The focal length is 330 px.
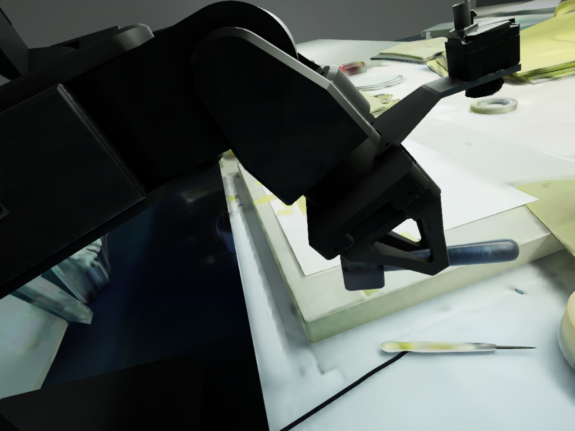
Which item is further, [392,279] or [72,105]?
[392,279]

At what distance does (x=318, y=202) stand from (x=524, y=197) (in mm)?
298

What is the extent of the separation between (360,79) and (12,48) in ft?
3.247

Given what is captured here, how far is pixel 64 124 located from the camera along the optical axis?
145mm

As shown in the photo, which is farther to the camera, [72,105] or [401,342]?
[401,342]

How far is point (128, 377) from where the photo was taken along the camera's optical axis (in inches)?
33.02

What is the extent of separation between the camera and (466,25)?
0.159 m

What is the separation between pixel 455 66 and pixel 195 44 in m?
0.130

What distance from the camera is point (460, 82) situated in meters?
0.166

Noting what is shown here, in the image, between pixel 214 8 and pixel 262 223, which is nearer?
pixel 214 8

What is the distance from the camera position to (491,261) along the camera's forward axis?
22.5cm

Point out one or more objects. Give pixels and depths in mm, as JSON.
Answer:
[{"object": "black tether cord", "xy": [370, 374], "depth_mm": 250}, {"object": "awl", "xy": [430, 348], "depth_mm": 255}, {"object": "small tape roll", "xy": [476, 109], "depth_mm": 695}, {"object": "small dark hammer", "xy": [479, 249], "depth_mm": 223}]

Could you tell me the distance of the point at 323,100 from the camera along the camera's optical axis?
0.468 ft

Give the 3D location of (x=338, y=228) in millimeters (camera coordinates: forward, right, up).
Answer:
(161, 25, -7)

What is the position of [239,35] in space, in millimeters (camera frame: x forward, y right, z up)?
(131, -19, 72)

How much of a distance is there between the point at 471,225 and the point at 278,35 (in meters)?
0.292

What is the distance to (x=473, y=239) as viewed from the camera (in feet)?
1.050

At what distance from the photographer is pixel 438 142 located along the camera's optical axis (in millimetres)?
533
